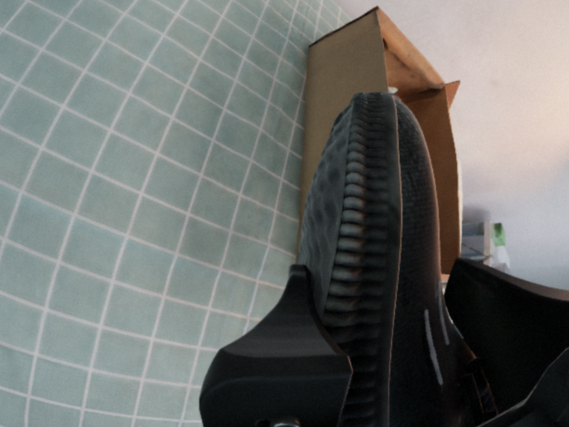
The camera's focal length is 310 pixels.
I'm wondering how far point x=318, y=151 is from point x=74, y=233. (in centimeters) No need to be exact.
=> 27 centimeters
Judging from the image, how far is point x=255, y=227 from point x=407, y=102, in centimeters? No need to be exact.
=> 37 centimeters
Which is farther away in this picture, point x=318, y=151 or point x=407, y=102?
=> point x=407, y=102
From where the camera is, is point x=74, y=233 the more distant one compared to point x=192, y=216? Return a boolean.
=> false
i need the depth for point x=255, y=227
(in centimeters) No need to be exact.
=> 32 centimeters
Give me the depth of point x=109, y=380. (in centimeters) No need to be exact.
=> 21 centimeters
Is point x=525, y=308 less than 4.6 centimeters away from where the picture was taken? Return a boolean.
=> false
